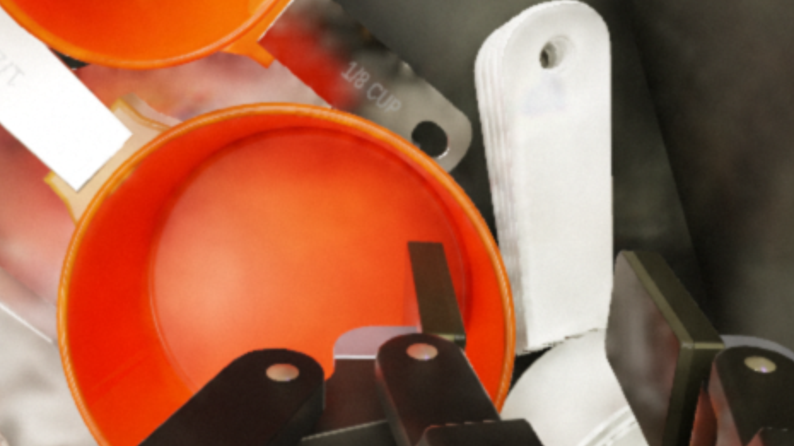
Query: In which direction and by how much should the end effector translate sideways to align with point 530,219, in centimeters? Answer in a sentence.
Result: The arm's lateral step to align the jaws with point 530,219 is 0.7 centimetres to the right.
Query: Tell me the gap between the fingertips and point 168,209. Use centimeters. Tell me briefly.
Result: Point 168,209 is located 7.2 centimetres from the end effector's fingertips.
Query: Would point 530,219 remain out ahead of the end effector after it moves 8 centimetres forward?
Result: No.
